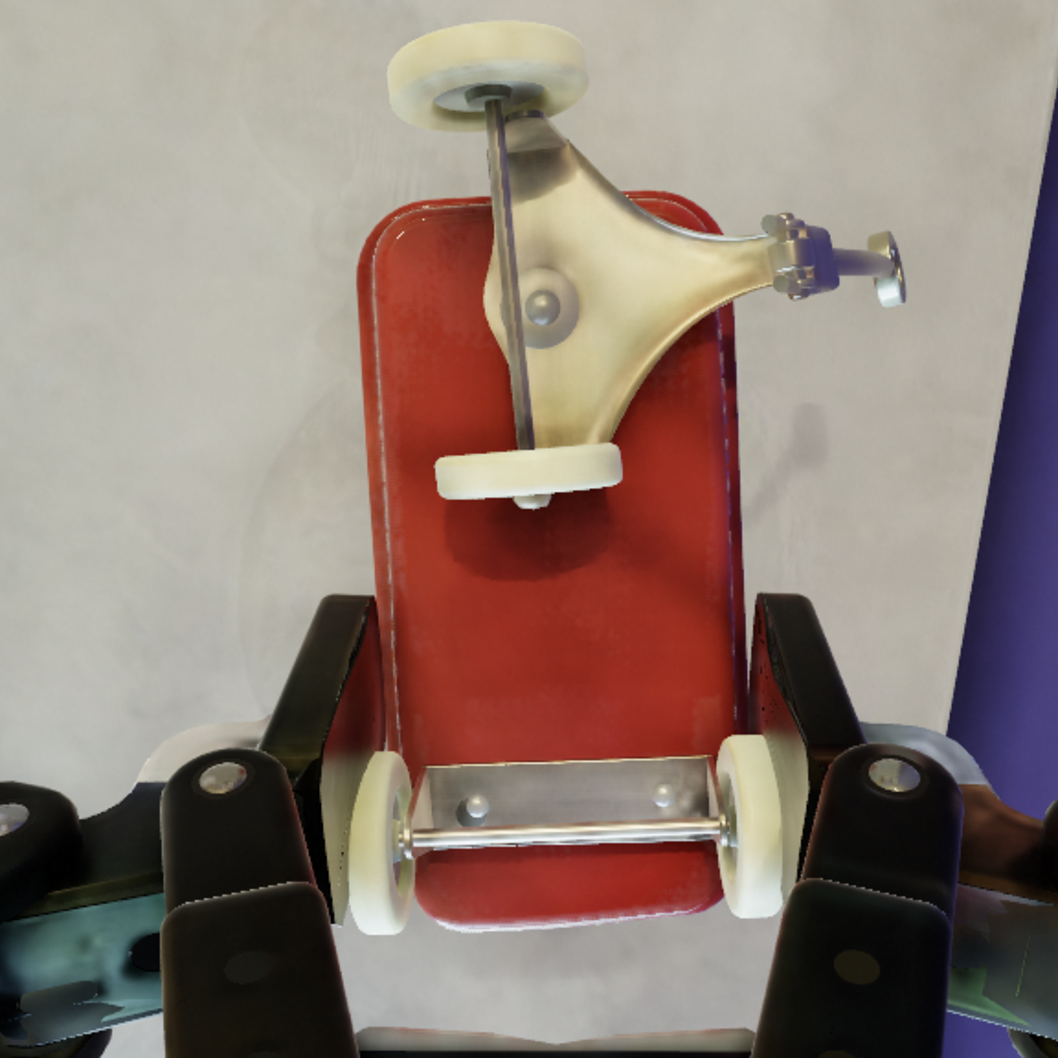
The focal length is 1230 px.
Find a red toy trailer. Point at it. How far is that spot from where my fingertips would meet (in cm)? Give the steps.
Where the fingertips would meet: pixel (565, 657), depth ≈ 16.2 cm
Red toy trailer: pixel (612, 333), depth ≈ 15.1 cm
Ahead = object depth - fingertip depth = 15.1 - 16.2 = -1.1 cm
Right of the fingertips ≈ 0.6 cm
Down from the fingertips ≈ -4.1 cm
Straight-line distance = √(ahead² + right² + down²) = √((-1.1)² + 0.6² + (-4.1)²) = 4.3 cm
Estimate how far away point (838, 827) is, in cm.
10.6
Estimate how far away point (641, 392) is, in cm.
15.4
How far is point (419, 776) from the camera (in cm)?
15.3
